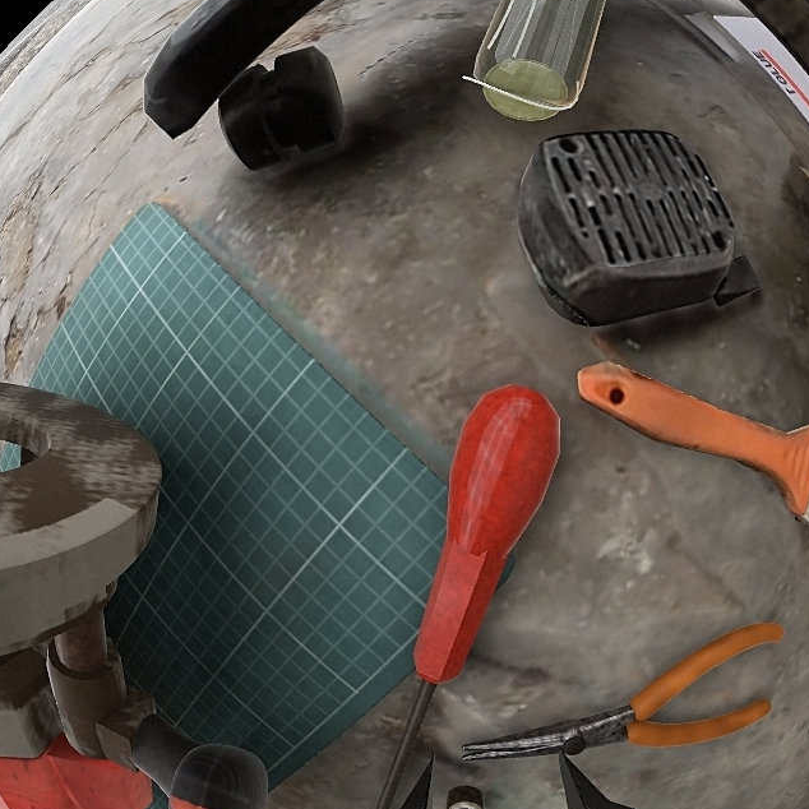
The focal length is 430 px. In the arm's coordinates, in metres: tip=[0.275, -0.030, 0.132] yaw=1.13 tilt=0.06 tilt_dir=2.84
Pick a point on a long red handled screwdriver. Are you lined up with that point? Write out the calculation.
Long red handled screwdriver: pixel (504, 498)
Where the gripper would land: (489, 666)
Offset right in the image: about 0.002 m
Offset up in the image: about 0.077 m
Image right, in the arm's axes = (cos(yaw), sin(yaw)) = (cos(1.13), sin(1.13)) = (0.427, 0.904)
Image up, in the arm's axes = (-sin(yaw), cos(yaw)) = (-0.904, 0.427)
Move = offset right * image right + offset up * image up = 0.002 * (0.427, 0.904) + 0.077 * (-0.904, 0.427) = (-0.069, 0.035) m
Goal = tip + move = (0.275, -0.030) + (-0.069, 0.035) = (0.206, 0.005) m
Length of the move = sqrt((-0.069)^2 + 0.035^2) = 0.077 m
Lined up (within 0.02 m)? 0.077 >= 0.02, so no
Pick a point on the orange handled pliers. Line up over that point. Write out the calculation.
Orange handled pliers: pixel (568, 739)
Where the gripper would land: (489, 666)
Offset right in the image: about 0.034 m
Offset up in the image: about -0.030 m
Image right, in the arm's axes = (cos(yaw), sin(yaw)) = (cos(1.13), sin(1.13)) = (0.427, 0.904)
Image up, in the arm's axes = (-sin(yaw), cos(yaw)) = (-0.904, 0.427)
Move = offset right * image right + offset up * image up = 0.034 * (0.427, 0.904) + (-0.030) * (-0.904, 0.427) = (0.042, 0.018) m
Goal = tip + move = (0.275, -0.030) + (0.042, 0.018) = (0.317, -0.012) m
Length of the move = sqrt(0.042^2 + 0.018^2) = 0.046 m
Lined up to begin with (within 0.02 m)? 0.046 >= 0.02, so no
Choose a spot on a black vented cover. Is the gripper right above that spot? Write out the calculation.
Black vented cover: pixel (587, 209)
Where the gripper would land: (489, 666)
Offset right in the image: about 0.034 m
Offset up in the image: about 0.179 m
Image right, in the arm's axes = (cos(yaw), sin(yaw)) = (cos(1.13), sin(1.13)) = (0.427, 0.904)
Image up, in the arm's axes = (-sin(yaw), cos(yaw)) = (-0.904, 0.427)
Move = offset right * image right + offset up * image up = 0.034 * (0.427, 0.904) + 0.179 * (-0.904, 0.427) = (-0.147, 0.107) m
Goal = tip + move = (0.275, -0.030) + (-0.147, 0.107) = (0.128, 0.077) m
Length of the move = sqrt((-0.147)^2 + 0.107^2) = 0.182 m
Lined up (within 0.02 m)? 0.182 >= 0.02, so no
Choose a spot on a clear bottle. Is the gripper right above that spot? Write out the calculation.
Clear bottle: pixel (530, 33)
Where the gripper would land: (489, 666)
Offset right in the image: about 0.018 m
Offset up in the image: about 0.267 m
Image right, in the arm's axes = (cos(yaw), sin(yaw)) = (cos(1.13), sin(1.13)) = (0.427, 0.904)
Image up, in the arm's axes = (-sin(yaw), cos(yaw)) = (-0.904, 0.427)
Move = offset right * image right + offset up * image up = 0.018 * (0.427, 0.904) + 0.267 * (-0.904, 0.427) = (-0.234, 0.130) m
Goal = tip + move = (0.275, -0.030) + (-0.234, 0.130) = (0.041, 0.100) m
Length of the move = sqrt((-0.234)^2 + 0.130^2) = 0.268 m
Lined up (within 0.02 m)? 0.268 >= 0.02, so no
